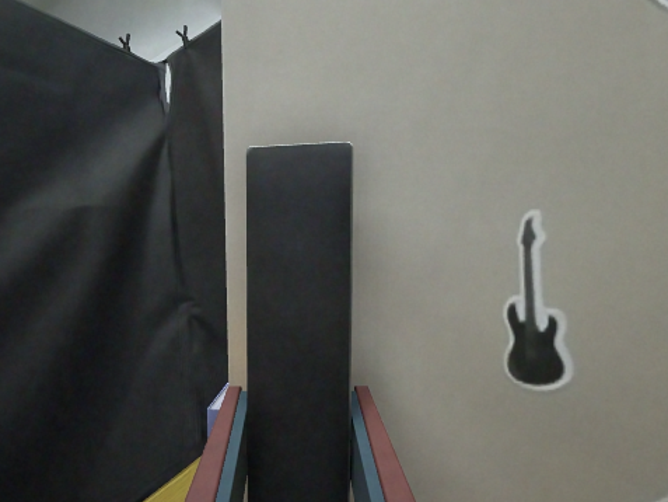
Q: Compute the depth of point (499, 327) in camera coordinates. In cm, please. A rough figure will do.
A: 11 cm
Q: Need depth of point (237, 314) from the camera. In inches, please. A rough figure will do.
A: 4 in
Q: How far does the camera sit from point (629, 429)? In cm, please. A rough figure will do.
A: 12 cm
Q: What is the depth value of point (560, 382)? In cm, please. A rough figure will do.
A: 11 cm
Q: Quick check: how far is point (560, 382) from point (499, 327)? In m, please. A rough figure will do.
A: 0.03 m
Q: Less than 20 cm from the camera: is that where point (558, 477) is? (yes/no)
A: yes
